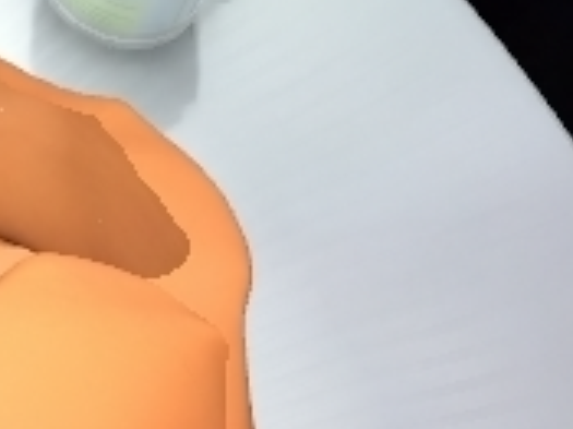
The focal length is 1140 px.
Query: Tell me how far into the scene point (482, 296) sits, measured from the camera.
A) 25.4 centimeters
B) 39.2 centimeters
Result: B
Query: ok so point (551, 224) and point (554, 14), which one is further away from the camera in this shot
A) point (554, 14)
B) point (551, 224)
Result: A
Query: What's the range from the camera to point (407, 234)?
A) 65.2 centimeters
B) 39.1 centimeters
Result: B
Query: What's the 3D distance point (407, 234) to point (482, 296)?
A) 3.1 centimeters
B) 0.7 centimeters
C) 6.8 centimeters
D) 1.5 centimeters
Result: A
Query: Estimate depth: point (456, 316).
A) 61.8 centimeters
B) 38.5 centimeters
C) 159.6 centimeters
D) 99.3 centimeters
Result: B
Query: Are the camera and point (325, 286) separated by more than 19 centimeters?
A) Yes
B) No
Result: A
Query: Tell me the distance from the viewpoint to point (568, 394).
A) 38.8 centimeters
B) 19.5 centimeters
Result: A
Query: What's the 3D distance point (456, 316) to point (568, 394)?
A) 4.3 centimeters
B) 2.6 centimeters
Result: A
